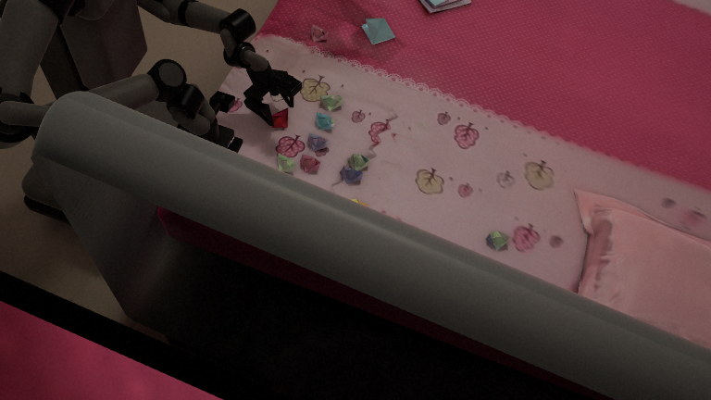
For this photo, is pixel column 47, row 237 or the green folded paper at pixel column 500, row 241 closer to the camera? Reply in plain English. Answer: Pixel column 47, row 237 and the green folded paper at pixel column 500, row 241 differ in depth, and the closer of them is the green folded paper at pixel column 500, row 241.
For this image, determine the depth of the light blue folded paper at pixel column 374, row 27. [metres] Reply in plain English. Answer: The depth at the light blue folded paper at pixel column 374, row 27 is 1.86 m.
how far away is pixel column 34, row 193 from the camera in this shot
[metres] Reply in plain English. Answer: Pixel column 34, row 193 appears at a camera distance of 1.85 m.
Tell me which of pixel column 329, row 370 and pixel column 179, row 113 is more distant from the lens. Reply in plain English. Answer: Measured from the camera, the farther of pixel column 329, row 370 and pixel column 179, row 113 is pixel column 329, row 370.
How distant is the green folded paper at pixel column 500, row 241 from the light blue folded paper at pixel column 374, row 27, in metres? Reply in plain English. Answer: The distance of the light blue folded paper at pixel column 374, row 27 from the green folded paper at pixel column 500, row 241 is about 0.70 m.
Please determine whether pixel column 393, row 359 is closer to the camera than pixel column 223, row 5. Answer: Yep
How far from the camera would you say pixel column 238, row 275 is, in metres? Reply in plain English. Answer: Looking through the camera, pixel column 238, row 275 is about 1.70 m away.
